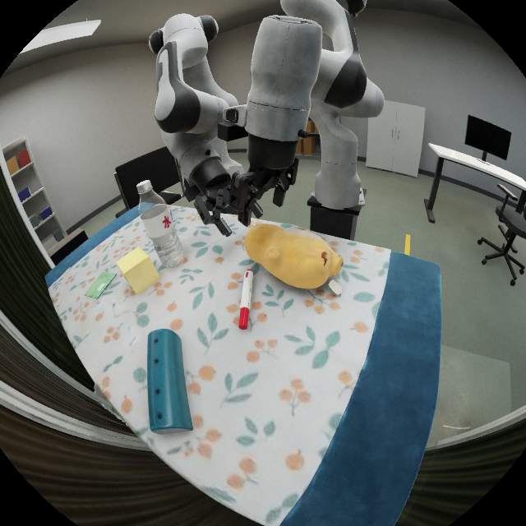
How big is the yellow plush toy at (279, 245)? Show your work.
Actual size ≈ 17.9 cm
Endpoints: (250, 228), (329, 276)
Apparent size = √((329 - 250)² + (276 - 228)²) = 92 px
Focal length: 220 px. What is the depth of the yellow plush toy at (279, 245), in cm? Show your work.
Distance = focal length · actual size / apparent size = 220 · 17.9 / 92 = 42.8 cm
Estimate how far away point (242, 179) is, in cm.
29.5
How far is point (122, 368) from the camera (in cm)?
31.1
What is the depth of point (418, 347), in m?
0.289
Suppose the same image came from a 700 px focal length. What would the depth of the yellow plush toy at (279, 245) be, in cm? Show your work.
Distance = focal length · actual size / apparent size = 700 · 17.9 / 92 = 136.2 cm
